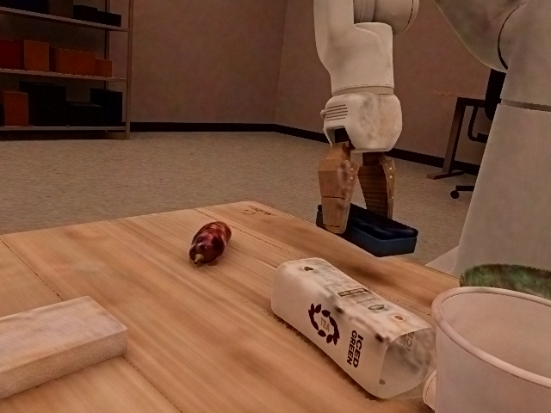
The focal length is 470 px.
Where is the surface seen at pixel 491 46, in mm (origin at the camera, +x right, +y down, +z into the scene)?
(401, -297, 873)

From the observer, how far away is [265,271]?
23.58 inches

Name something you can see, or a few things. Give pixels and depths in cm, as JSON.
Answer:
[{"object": "white bottle", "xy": [401, 344], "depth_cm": 35.7}, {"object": "pale flat box", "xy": [55, 332], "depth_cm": 37.4}]

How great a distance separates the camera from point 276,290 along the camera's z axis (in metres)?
0.473

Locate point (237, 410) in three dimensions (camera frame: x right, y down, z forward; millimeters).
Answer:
(-28, 151, 345)

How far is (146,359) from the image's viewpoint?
393 mm

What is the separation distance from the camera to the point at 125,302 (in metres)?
0.481

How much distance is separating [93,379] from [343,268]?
0.365 m

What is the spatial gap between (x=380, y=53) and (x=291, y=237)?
312 mm

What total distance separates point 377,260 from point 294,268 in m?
0.255

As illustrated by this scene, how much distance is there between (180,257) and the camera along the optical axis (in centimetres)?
61.1

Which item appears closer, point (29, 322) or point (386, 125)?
point (29, 322)

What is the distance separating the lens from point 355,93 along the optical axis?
55.7 cm

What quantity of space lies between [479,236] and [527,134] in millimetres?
194

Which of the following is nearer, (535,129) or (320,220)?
(320,220)

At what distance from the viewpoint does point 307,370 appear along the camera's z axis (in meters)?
0.404

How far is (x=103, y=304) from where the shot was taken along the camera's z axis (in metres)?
0.473

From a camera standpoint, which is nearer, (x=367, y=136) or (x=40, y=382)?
(x=40, y=382)
